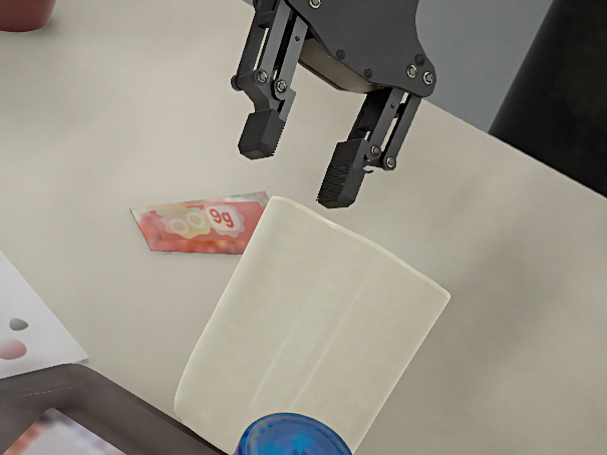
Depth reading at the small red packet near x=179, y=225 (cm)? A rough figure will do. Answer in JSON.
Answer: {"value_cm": 71}
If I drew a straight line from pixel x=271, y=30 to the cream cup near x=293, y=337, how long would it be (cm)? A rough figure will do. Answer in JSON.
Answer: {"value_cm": 13}
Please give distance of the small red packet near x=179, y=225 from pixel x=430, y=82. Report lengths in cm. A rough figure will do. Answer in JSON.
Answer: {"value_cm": 18}
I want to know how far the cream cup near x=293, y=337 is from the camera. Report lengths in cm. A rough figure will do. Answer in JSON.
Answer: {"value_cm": 54}
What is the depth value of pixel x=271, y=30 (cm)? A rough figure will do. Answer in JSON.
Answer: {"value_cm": 55}
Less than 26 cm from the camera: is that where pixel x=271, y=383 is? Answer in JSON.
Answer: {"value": false}
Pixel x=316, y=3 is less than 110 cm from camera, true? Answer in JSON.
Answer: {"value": true}
